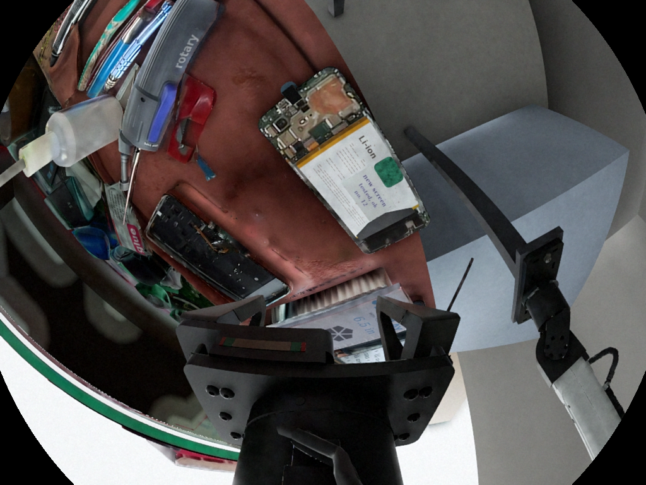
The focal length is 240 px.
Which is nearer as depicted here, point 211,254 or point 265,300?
point 211,254

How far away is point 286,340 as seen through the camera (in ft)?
0.279

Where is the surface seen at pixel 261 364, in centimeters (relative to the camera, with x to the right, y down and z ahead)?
(-2.1, 4.2, 7.4)

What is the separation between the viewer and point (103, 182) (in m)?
0.194

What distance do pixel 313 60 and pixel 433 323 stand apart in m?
0.174

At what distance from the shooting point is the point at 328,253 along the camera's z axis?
244 millimetres

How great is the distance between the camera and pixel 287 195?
0.203 m

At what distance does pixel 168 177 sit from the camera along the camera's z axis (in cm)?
19.3

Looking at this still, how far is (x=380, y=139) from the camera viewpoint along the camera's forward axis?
0.521 feet

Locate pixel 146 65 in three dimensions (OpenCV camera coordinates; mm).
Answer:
(-129, -129, 106)

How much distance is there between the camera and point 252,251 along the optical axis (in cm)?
24.8

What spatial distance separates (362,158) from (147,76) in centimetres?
17.7

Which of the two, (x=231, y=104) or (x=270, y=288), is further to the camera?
(x=270, y=288)

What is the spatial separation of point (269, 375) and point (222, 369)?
17 millimetres

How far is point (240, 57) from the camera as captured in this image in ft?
0.424

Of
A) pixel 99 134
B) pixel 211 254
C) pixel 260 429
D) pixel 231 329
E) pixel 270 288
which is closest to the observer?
pixel 260 429

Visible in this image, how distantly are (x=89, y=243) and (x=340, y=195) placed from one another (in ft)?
1.116
